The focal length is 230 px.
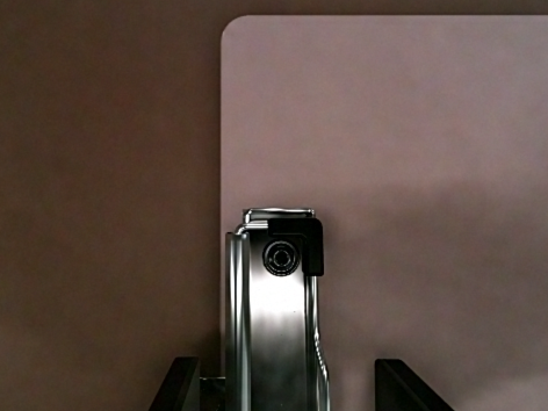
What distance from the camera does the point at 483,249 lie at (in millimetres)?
77

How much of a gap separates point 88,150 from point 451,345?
122mm

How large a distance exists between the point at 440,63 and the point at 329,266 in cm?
7.2

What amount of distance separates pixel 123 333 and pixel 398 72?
0.378 ft

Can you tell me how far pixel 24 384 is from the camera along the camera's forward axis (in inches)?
2.41

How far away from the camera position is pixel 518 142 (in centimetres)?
8.0

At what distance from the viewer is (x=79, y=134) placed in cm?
6.4

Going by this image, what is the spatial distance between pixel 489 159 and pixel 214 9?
0.323ft

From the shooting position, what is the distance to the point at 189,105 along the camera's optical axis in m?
0.069

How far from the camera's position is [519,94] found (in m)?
0.080

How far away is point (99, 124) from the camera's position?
2.55 inches

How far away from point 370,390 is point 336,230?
0.045 m

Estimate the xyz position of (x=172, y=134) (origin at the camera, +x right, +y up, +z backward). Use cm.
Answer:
(-3.3, 2.3, -6.8)

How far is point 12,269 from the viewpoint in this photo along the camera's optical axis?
61 millimetres

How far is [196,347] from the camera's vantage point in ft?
0.224

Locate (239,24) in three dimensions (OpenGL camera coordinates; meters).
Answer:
(-0.012, 0.057, -0.068)

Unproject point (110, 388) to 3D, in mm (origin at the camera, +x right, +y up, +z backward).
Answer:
(-49, -53, -65)

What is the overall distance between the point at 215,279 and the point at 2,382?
0.068m
